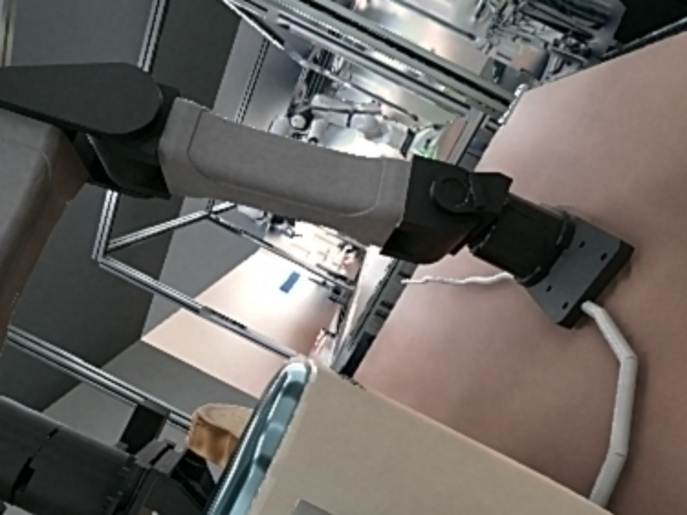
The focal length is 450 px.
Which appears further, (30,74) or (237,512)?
(30,74)

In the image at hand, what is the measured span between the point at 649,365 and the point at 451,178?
7.57 inches

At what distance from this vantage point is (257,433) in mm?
144

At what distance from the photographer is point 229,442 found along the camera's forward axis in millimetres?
216

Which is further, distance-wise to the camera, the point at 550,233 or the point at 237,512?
the point at 550,233

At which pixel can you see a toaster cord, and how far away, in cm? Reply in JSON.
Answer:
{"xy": [609, 471], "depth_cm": 21.9}

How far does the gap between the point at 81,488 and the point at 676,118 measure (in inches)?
19.15

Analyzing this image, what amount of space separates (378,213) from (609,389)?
198 mm

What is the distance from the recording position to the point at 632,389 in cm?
24.2

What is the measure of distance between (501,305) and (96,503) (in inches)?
16.29

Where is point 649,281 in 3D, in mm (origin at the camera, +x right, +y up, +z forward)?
(184, -19, 289)

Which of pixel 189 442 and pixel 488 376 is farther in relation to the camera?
pixel 488 376

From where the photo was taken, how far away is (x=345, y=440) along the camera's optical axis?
5.86 inches

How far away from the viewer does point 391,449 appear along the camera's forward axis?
0.502 feet

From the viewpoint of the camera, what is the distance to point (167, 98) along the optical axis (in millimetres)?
363

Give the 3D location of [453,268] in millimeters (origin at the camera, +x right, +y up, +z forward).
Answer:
(178, -30, 774)

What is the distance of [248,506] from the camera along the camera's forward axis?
0.133m

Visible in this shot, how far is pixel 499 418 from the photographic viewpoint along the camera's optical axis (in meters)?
0.361
